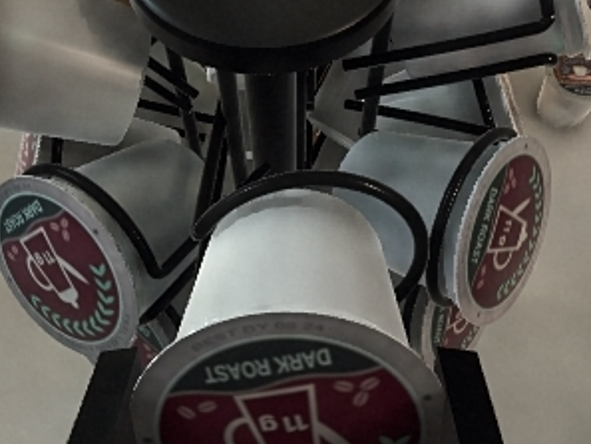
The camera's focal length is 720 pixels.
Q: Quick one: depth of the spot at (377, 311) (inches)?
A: It's roughly 4.5 in from the lens.
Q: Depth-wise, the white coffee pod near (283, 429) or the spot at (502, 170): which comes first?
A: The white coffee pod near (283, 429) is nearer the lens.
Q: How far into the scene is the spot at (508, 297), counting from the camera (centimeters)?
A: It's 19.5 cm away.
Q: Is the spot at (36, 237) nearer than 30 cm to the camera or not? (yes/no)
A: yes
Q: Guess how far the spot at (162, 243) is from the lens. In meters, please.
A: The spot at (162, 243) sits about 0.179 m away.
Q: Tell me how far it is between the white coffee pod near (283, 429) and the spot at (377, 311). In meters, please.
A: My estimate is 0.023 m.
